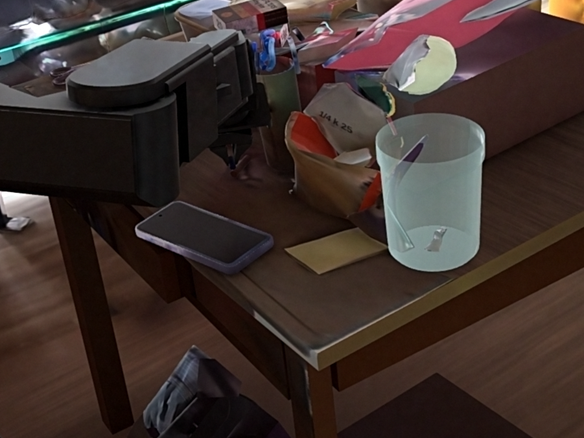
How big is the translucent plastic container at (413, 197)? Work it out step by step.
Physical size ≈ 17.7 cm
Edges: (430, 113), (430, 271)
Size in the image = 271 - 113 = 158 px
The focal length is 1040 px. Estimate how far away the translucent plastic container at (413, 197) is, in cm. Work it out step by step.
Depth = focal length × physical size / size in the image = 1040 × 17.7 / 158 = 116.5 cm
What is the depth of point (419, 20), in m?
1.248
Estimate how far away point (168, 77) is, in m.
0.870
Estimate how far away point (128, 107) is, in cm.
84.2
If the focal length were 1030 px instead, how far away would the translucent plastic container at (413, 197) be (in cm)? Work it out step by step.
Depth = focal length × physical size / size in the image = 1030 × 17.7 / 158 = 115.4 cm
